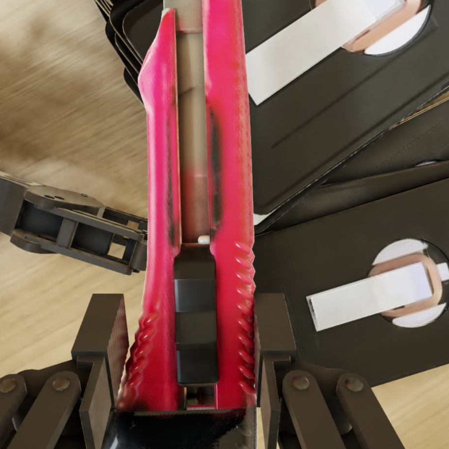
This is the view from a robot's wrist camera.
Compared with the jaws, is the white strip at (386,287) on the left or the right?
right
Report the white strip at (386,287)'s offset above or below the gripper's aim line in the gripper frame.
down: 78 millimeters
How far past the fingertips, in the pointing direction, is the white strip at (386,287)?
115 millimeters
